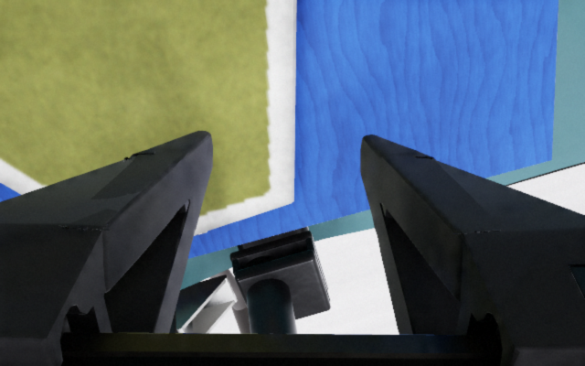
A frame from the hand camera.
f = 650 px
The scene depth at pixel 456,59 is 19.3 cm.
Straight-line range from the fingertips to pixel 217,26: 3.8 cm.
The distance from the fingertips to pixel 487,6 is 7.3 cm.
